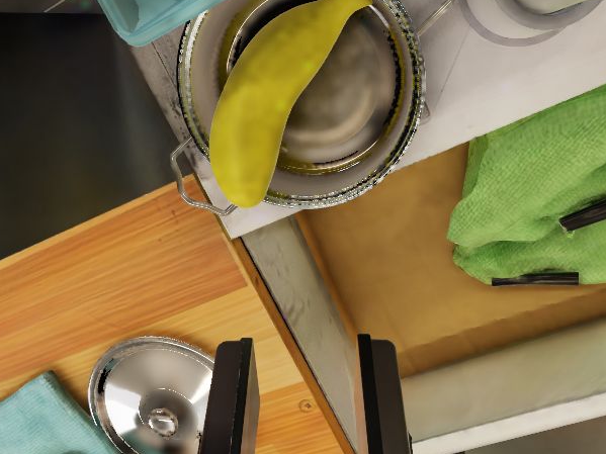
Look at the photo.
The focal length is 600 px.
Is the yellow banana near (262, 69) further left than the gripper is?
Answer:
Yes
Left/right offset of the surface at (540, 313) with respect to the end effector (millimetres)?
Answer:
For the surface at (540, 313): 137 mm to the right.
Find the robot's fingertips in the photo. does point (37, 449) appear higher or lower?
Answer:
In the photo, point (37, 449) appears lower than the robot's fingertips.
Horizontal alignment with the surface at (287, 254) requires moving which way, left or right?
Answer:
The answer is left.
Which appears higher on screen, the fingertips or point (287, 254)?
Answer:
Point (287, 254) is higher in the picture.
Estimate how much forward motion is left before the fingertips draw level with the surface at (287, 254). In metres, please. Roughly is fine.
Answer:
About 0.20 m.
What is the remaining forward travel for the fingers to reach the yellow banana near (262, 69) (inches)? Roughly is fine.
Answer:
6 in more.
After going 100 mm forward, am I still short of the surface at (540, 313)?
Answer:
Yes
